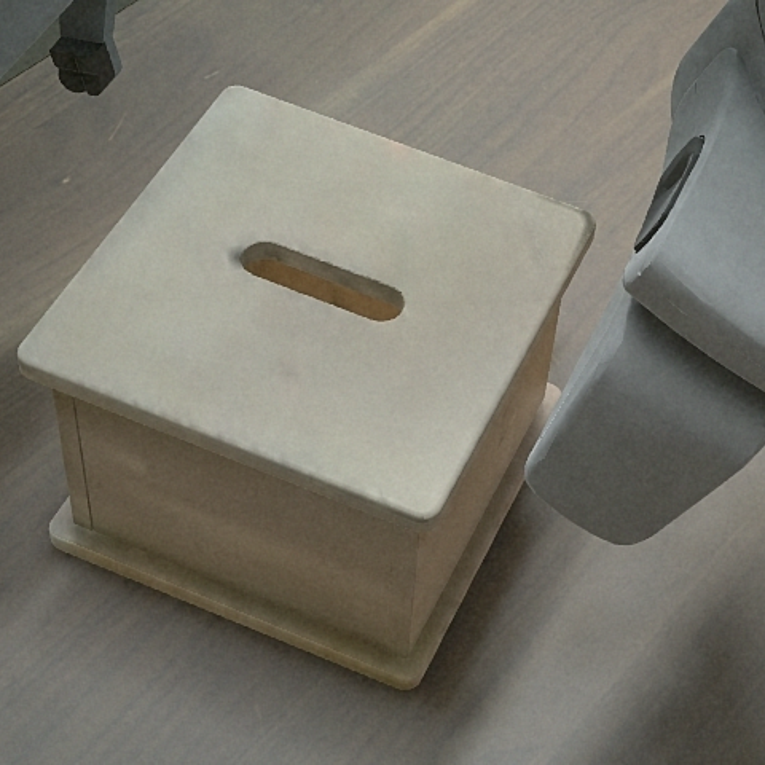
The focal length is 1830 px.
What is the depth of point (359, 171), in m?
0.661
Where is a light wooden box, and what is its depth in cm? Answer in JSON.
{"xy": [400, 498], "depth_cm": 57.3}
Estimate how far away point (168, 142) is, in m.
0.816
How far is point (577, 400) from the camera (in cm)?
46.9
